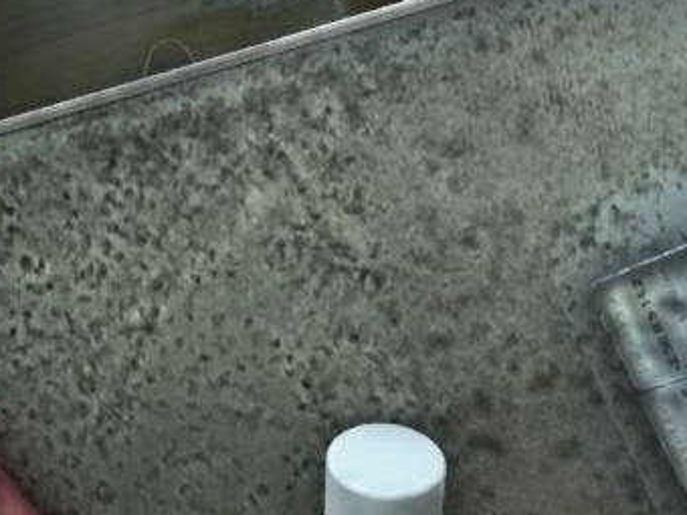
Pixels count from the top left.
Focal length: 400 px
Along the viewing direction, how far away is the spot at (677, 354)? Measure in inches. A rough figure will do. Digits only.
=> 4
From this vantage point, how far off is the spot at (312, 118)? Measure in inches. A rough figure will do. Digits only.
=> 4
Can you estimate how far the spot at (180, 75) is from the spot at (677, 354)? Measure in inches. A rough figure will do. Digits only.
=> 6
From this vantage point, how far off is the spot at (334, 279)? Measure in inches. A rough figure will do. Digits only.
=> 4
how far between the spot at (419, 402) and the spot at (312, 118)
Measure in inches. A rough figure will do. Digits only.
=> 3
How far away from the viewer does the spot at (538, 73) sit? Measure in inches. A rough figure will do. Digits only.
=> 4
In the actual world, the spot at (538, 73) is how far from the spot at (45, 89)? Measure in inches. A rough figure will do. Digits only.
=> 50
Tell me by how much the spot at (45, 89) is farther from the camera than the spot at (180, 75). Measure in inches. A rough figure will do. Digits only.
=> 37
